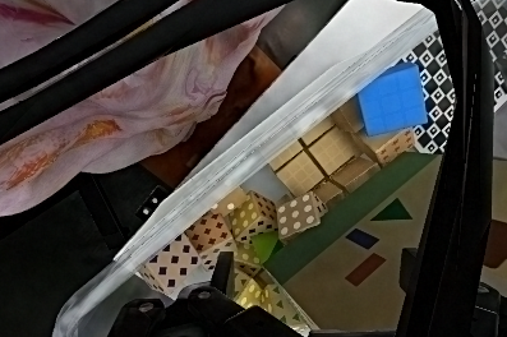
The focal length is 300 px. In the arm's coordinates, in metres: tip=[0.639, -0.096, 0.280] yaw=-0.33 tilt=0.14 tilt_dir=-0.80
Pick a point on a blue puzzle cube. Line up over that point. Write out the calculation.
Blue puzzle cube: pixel (391, 97)
Going straight down, the gripper lands at: (250, 157)
Offset right in the picture ~ 0.120 m
Offset up in the picture ~ 0.089 m
Picture right, in the arm's axes = (cos(yaw), sin(yaw)) = (cos(-0.33), sin(-0.33)) = (0.946, -0.324)
Picture up, in the arm's axes = (-sin(yaw), cos(yaw)) = (0.324, 0.946)
Move = offset right * picture right + offset up * picture up = 0.120 * (0.946, -0.324) + 0.089 * (0.324, 0.946) = (0.142, 0.045) m
Goal = tip + move = (0.639, -0.096) + (0.142, 0.045) = (0.781, -0.051) m
Length of the move = sqrt(0.142**2 + 0.045**2) = 0.149 m
Lined up before the move (within 0.02 m)? 0.149 >= 0.02, so no
